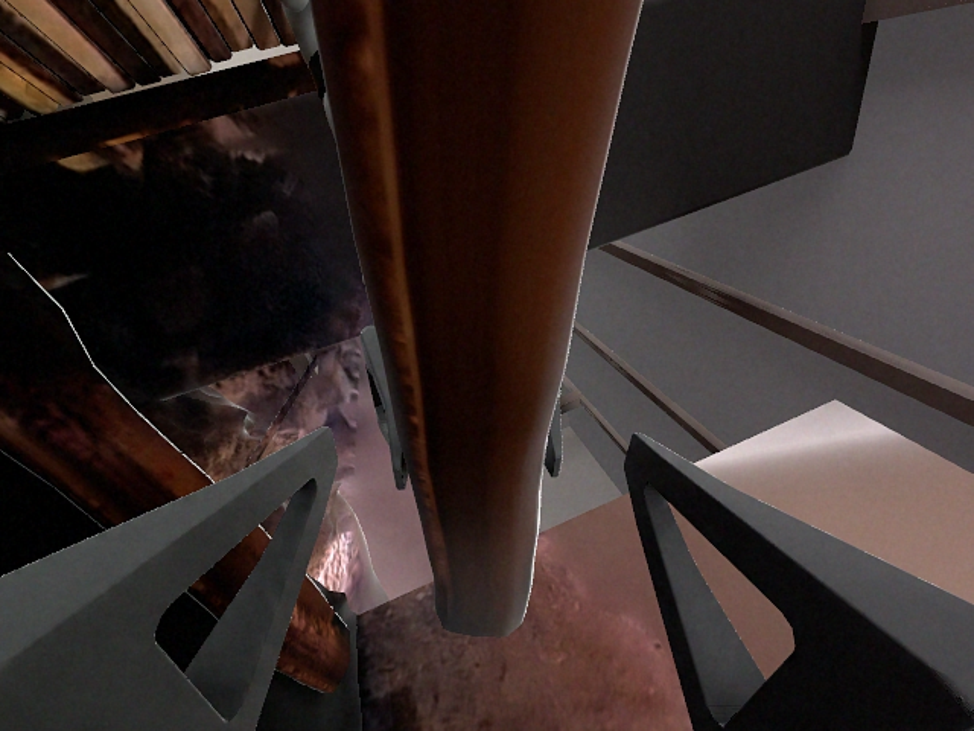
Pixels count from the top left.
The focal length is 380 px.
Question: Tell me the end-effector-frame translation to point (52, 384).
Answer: Left by 25.0 cm, down by 4.1 cm, forward by 9.4 cm.

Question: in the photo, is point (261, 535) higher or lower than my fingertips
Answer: Lower.

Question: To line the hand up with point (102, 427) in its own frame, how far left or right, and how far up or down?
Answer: Left by 24.2 cm, down by 7.5 cm.

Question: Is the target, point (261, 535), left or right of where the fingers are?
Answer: Left.

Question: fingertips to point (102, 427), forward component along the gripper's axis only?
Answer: 9.8 cm.

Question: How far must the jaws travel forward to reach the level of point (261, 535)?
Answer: 12.3 cm.

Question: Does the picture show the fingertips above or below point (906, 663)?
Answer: Above.

